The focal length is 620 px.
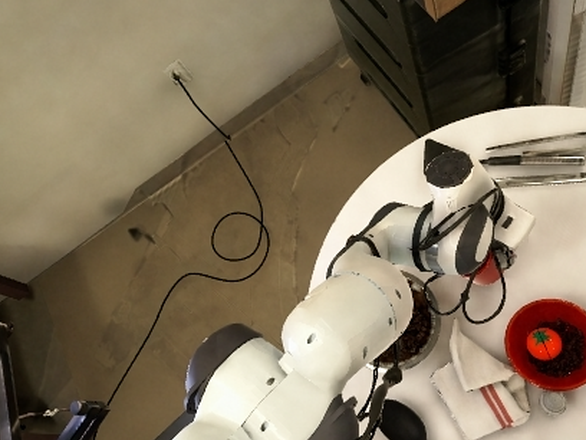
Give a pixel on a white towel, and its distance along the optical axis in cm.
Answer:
(464, 388), 111.5 cm

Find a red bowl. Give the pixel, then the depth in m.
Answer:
(529, 317), 1.161 m

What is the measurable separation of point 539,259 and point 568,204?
0.413ft

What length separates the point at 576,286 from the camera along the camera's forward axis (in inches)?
46.31

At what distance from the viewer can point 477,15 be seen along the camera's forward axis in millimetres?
1451

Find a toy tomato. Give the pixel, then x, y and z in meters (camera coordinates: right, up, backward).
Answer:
(553, 347), at (0.462, -0.225, -1.098)

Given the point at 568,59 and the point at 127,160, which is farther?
the point at 127,160

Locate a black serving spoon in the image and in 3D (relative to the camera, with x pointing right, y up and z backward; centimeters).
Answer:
(395, 430), at (19.7, -40.4, -118.3)

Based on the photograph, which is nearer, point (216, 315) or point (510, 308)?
point (510, 308)

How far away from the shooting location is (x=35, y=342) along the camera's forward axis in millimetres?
2415

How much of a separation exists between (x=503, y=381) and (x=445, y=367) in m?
0.104

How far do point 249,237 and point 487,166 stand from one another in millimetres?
1128

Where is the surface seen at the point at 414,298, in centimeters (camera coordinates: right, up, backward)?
(24.4, -15.8, -124.4)

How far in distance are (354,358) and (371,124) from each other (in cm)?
168.0

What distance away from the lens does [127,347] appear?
2276mm

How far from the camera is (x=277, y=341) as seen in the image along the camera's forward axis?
209.6 centimetres

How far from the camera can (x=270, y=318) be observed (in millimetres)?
2133

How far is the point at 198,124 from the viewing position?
2284 mm

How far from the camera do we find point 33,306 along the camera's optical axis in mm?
2476

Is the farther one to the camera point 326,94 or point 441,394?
point 326,94

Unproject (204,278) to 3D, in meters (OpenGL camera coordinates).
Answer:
(-0.327, -0.215, -2.268)
